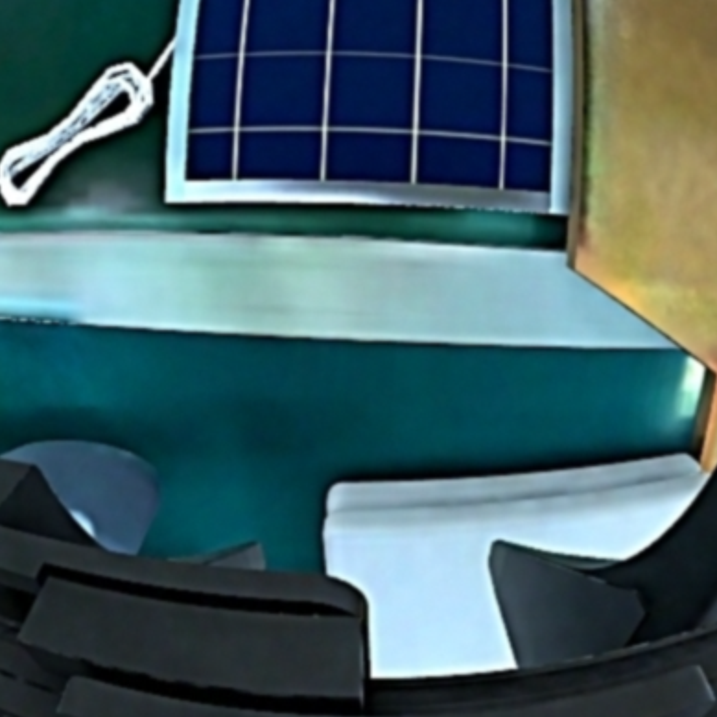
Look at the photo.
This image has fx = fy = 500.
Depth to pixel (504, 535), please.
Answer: 0.185 m.
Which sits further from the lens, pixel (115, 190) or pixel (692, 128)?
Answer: Pixel (115, 190).
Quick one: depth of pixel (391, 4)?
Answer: 0.165 m.
